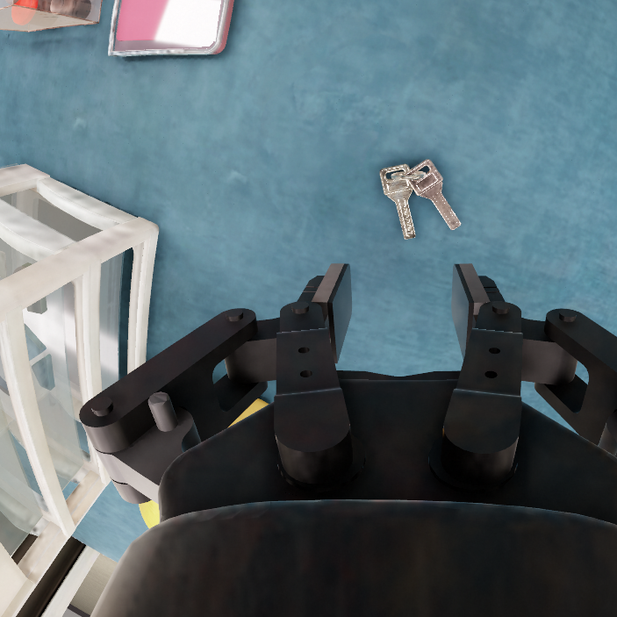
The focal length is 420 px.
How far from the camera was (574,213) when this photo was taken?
0.665ft

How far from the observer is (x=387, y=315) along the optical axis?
258 mm

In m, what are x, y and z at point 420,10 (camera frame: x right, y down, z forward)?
(0.054, -0.158, 0.174)

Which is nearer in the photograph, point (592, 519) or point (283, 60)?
point (592, 519)

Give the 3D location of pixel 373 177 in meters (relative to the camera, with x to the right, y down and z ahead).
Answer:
(0.035, -0.073, 0.222)

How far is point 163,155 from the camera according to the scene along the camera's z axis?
9.67 inches

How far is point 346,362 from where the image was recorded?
0.922ft

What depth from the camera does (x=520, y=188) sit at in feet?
0.67

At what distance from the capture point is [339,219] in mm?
238

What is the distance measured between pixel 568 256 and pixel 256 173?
0.643 feet

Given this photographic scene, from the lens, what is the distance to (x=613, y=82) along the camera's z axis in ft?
0.53

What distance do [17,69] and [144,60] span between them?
0.14 m

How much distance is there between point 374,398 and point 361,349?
0.632 feet

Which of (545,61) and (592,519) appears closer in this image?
(592,519)

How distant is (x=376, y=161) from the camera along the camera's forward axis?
0.22m

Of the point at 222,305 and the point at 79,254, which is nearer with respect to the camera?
the point at 79,254

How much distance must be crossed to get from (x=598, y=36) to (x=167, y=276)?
0.32 meters
